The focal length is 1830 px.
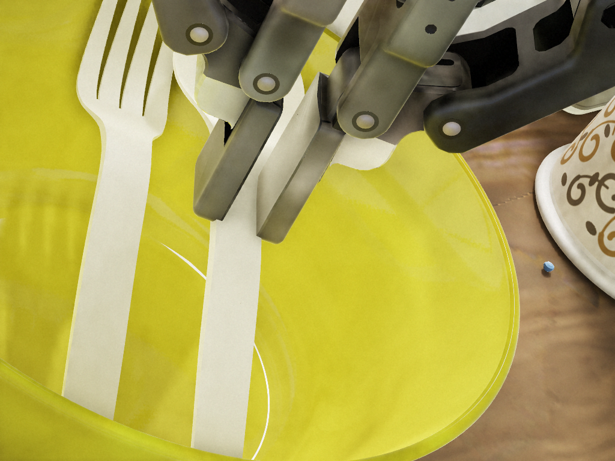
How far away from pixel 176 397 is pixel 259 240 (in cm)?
5.8

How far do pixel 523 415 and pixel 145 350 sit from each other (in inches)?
4.70

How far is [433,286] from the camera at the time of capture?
465 millimetres

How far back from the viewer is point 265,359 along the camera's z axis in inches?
19.12

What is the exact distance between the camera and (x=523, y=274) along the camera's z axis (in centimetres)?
57.5

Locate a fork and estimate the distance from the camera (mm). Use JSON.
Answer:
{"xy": [130, 137], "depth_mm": 444}

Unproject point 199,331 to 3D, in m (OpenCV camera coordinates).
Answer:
(-0.028, 0.027, 0.483)

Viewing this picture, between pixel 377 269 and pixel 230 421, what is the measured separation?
0.343ft

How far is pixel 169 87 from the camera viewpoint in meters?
0.476

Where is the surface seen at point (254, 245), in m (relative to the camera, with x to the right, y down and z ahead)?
(-0.012, 0.004, 0.422)

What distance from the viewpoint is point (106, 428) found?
1.162 ft

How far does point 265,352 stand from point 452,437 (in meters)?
0.100

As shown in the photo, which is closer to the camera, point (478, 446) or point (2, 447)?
point (2, 447)

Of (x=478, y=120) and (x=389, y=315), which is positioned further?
(x=389, y=315)

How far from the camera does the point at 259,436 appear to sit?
46.4 centimetres

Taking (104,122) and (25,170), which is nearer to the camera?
(104,122)

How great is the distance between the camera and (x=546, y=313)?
0.565 metres

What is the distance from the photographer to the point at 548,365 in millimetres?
547
